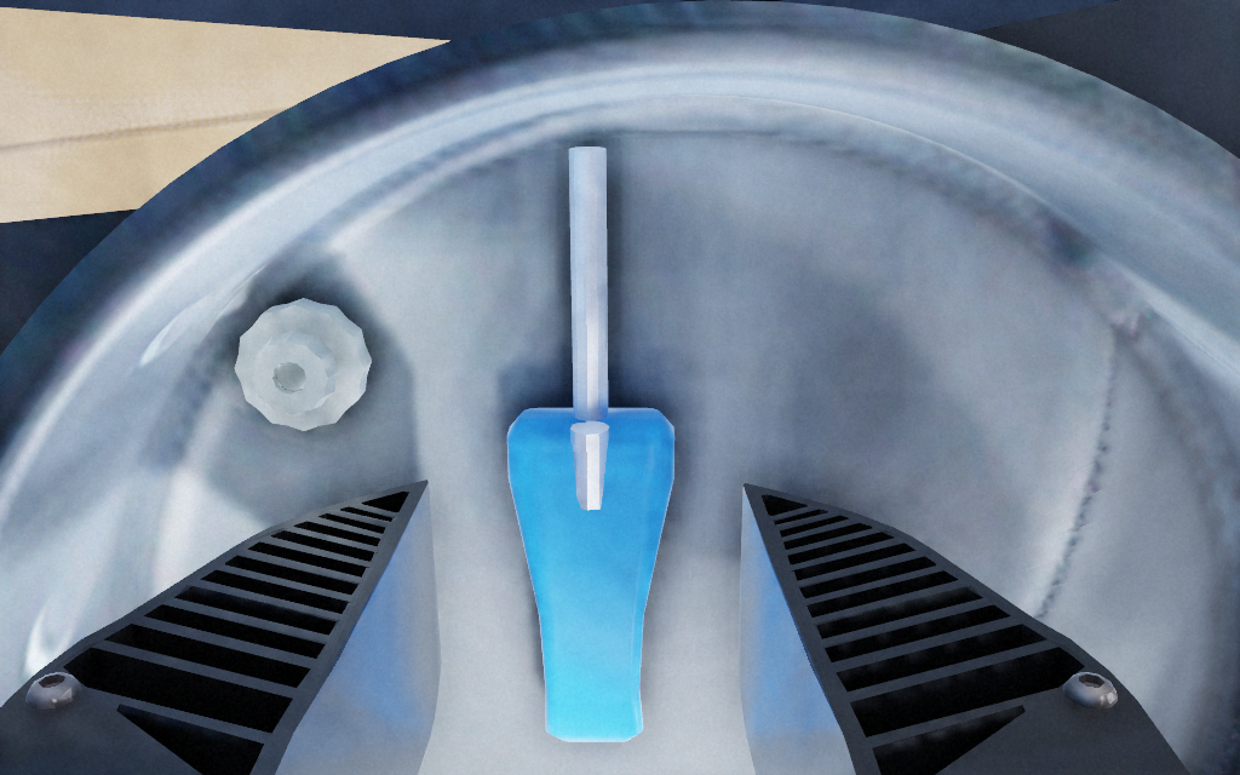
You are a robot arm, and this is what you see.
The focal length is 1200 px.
**Could you tell me whether the small nut would fit into a gap 2.8 centimetres wide?**
Yep

